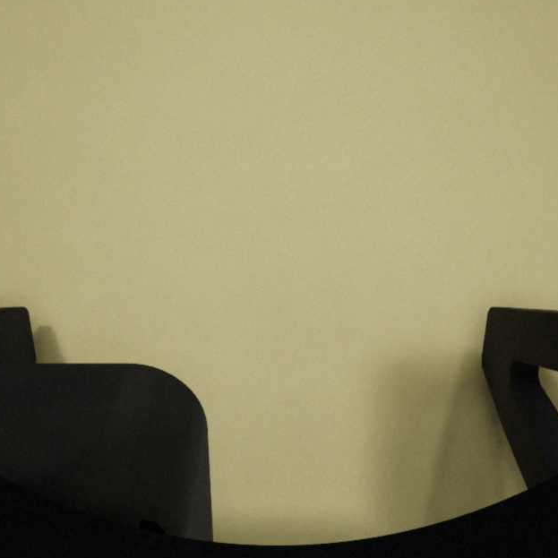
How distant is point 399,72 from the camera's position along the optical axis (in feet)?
0.504

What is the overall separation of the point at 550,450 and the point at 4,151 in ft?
0.461

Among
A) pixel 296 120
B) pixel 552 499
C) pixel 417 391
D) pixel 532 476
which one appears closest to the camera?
pixel 552 499

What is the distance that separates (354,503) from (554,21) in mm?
140

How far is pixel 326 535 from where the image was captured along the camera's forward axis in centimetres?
11.7

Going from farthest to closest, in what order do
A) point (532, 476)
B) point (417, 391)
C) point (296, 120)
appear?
point (296, 120) → point (417, 391) → point (532, 476)

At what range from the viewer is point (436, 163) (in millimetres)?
145

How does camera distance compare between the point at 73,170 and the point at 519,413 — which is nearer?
the point at 519,413

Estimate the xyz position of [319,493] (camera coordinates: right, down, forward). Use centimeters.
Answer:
(0.8, 4.5, 11.9)

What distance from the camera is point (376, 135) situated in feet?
0.483

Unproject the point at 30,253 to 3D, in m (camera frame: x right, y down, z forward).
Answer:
(-0.060, -0.006, 0.137)

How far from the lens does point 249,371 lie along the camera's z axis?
0.128m

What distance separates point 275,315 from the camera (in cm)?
13.2

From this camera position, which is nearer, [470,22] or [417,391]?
[417,391]

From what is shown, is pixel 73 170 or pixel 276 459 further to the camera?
pixel 73 170

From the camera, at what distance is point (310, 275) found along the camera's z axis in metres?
0.135

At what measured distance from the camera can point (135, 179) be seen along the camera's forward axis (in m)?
0.143

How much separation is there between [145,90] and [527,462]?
0.411 ft

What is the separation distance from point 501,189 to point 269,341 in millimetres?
69

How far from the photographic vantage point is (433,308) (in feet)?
0.436

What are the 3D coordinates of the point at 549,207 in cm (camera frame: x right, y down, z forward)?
(6.7, -1.8, 14.1)

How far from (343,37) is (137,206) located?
0.073m

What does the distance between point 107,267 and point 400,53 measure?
9.7cm
